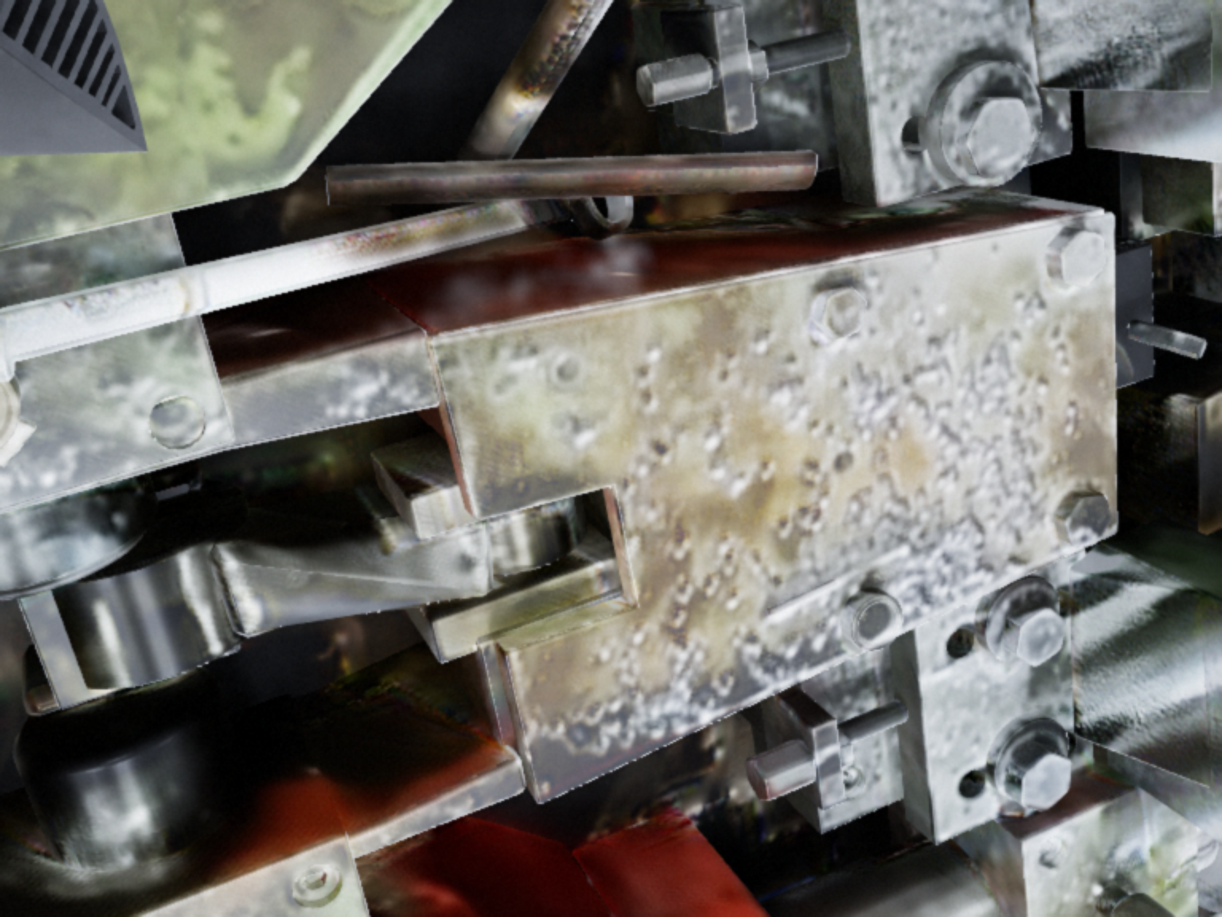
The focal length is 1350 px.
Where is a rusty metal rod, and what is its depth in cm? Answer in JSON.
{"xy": [726, 179], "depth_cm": 46.8}
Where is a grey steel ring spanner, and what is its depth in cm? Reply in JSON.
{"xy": [91, 319], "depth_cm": 33.5}
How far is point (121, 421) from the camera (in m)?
0.373
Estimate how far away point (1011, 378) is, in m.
0.488
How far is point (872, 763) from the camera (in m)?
0.587
